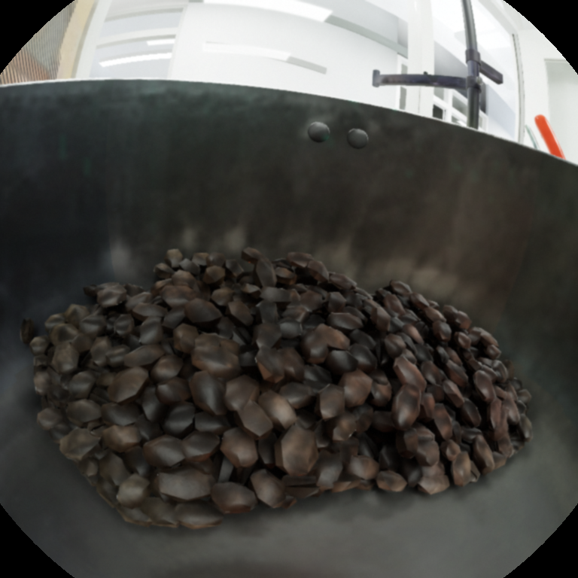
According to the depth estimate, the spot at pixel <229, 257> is 10.5 cm from the camera.
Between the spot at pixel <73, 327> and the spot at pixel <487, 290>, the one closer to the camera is the spot at pixel <73, 327>.
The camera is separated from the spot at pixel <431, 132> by 8.0 cm.
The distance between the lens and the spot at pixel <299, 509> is 4.3 cm.
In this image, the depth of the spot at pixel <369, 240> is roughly 10.7 cm.
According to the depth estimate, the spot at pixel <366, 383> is 6.2 cm from the camera.
